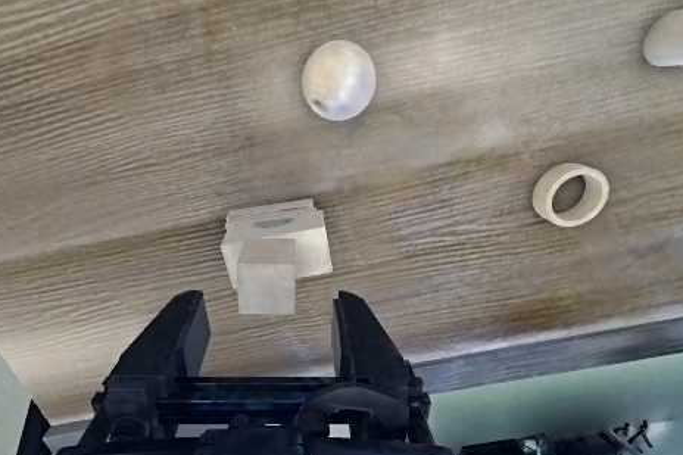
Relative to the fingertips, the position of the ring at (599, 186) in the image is higher.
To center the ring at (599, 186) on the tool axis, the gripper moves 213 millimeters to the right and 26 millimeters up.
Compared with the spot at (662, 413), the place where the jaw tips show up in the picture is higher.
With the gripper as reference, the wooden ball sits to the right.
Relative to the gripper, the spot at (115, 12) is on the left.
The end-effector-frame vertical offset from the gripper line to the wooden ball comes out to 96 millimeters up.
